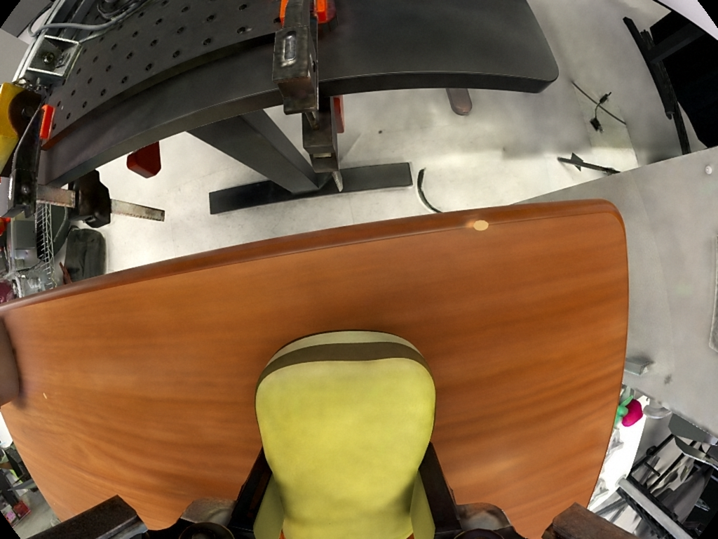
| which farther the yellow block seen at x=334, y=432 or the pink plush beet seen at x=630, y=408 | the pink plush beet |
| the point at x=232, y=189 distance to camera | 81 centimeters |
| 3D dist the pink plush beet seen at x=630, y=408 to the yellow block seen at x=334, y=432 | 72 centimeters |
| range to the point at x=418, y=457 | 6 centimeters |
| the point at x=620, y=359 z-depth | 12 centimeters |
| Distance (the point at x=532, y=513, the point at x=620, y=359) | 11 centimeters |
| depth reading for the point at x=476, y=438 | 12 centimeters |
